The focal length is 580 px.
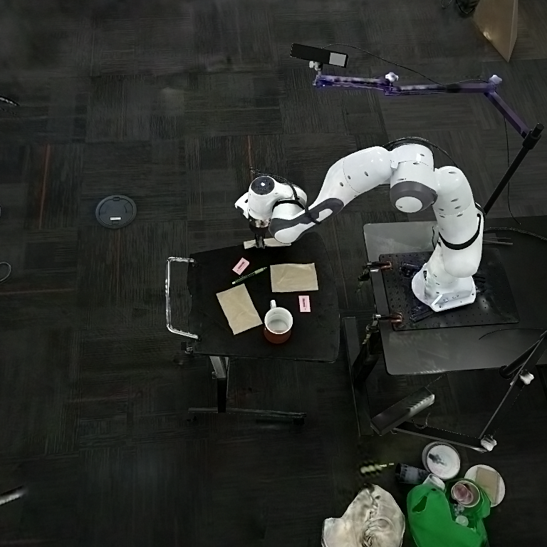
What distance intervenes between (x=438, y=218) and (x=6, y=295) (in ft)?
7.786

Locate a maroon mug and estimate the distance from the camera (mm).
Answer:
(272, 317), 1943 mm

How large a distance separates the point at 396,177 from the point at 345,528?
65.01 inches

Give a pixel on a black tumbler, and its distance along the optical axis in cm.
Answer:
(409, 477), 263.4 cm

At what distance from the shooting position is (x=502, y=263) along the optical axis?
2140 millimetres

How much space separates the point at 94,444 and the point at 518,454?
2026 millimetres

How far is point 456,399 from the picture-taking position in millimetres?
2895

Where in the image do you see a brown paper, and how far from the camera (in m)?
[280,281], 2.045 m

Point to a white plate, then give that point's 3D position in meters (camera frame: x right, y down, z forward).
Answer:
(446, 456), at (0.828, 0.872, 2.752)

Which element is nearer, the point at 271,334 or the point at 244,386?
the point at 271,334

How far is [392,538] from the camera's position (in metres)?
2.444

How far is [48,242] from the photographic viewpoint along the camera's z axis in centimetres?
321.5

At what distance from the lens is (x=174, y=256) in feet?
10.531

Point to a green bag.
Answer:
(454, 530)

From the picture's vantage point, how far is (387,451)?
2.758 metres

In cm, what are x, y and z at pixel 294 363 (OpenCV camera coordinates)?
(10.7, 46.0, 294.5)

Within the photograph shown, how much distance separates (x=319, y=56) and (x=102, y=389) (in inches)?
75.77

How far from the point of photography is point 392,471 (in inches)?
106.83

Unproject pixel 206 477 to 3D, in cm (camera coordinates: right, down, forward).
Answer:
(-31.1, 94.2, 266.4)

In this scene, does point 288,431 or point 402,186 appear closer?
point 402,186

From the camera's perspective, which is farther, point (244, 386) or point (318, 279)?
point (244, 386)

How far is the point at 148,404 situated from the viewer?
2.811m
